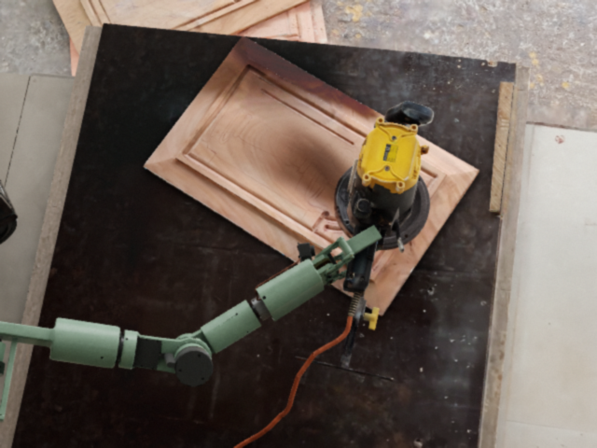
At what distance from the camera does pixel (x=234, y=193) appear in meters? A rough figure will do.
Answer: Roughly 2.1 m from the viewpoint.
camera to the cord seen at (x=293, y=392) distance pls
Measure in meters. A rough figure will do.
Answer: About 1.9 m.
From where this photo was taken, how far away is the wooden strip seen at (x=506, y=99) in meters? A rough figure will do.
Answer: It's 2.2 m away.
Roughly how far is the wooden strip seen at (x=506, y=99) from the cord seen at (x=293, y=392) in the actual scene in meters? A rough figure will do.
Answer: I get 0.7 m.
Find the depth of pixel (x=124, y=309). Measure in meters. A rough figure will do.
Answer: About 2.1 m.
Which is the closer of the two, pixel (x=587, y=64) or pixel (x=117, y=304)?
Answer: Pixel (x=117, y=304), I think.
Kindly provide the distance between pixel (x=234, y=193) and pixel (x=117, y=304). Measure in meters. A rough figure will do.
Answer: Around 0.3 m.
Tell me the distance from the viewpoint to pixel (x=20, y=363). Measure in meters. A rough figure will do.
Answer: I'd say 2.1 m.
